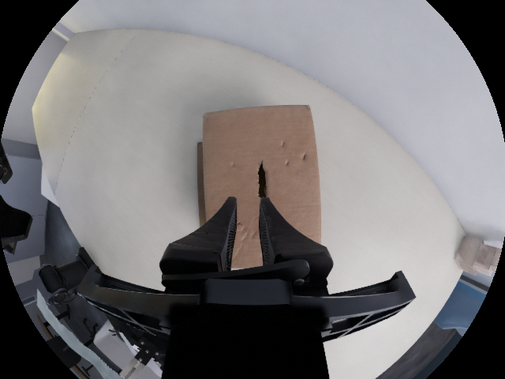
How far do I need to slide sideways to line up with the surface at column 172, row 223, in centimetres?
left: 15.1 centimetres
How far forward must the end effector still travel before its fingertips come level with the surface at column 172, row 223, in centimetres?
13.8 centimetres
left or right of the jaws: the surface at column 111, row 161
left
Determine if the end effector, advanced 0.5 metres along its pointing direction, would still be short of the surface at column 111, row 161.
nope
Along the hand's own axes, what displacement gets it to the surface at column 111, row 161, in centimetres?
left: 34.0 centimetres, down: 2.9 centimetres, forward: 22.1 centimetres
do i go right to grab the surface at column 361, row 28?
yep
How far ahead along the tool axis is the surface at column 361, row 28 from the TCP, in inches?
3.9 inches
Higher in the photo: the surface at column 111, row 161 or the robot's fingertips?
the surface at column 111, row 161
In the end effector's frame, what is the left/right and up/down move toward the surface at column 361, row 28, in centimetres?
right: 14.1 centimetres, up: 18.9 centimetres
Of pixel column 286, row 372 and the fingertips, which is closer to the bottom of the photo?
pixel column 286, row 372
